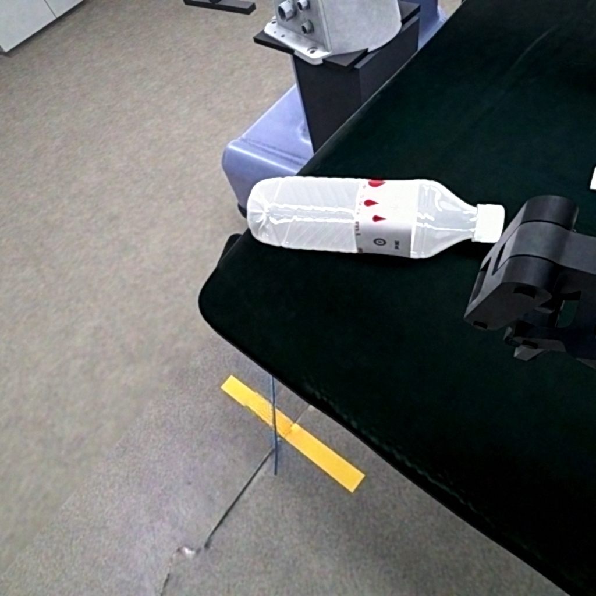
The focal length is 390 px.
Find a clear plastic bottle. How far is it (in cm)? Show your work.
Pixel: (385, 216)
Edge pixels: (247, 214), (485, 220)
Size in the image = √((485 − 247)² + (220 − 214)²) = 238 px
Real size ≈ 21.1 cm
Distance = focal length × real size / size in the image = 390 × 21.1 / 238 = 34.6 cm
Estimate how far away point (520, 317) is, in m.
0.139
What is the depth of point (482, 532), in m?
0.270
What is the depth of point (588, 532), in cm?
24.5
